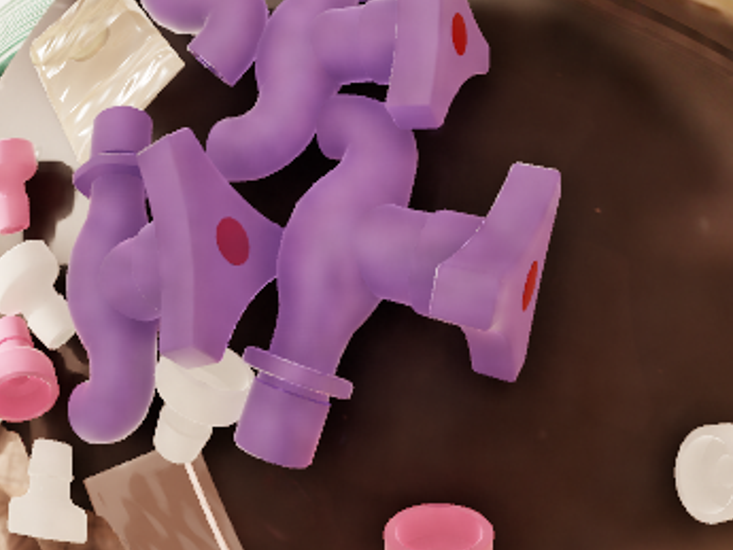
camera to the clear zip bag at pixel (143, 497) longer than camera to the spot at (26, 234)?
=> no
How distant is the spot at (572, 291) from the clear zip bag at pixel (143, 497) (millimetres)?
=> 131
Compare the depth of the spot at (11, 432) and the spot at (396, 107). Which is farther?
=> spot at (11, 432)
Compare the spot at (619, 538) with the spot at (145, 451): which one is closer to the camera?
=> spot at (619, 538)
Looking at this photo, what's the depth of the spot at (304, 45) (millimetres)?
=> 120
